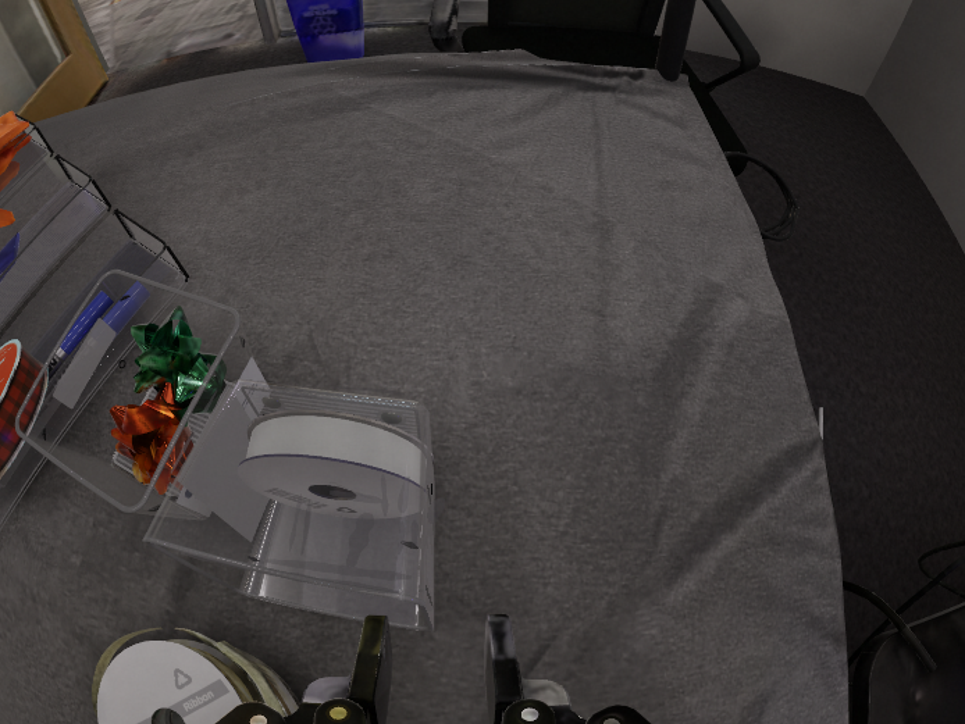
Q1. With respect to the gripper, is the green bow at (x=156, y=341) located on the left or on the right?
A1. left

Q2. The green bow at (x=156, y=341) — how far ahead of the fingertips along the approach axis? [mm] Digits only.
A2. 102

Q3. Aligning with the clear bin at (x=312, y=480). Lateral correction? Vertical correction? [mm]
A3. left: 42, up: 42

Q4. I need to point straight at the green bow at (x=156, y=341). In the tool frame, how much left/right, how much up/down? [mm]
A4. left: 144, up: 80

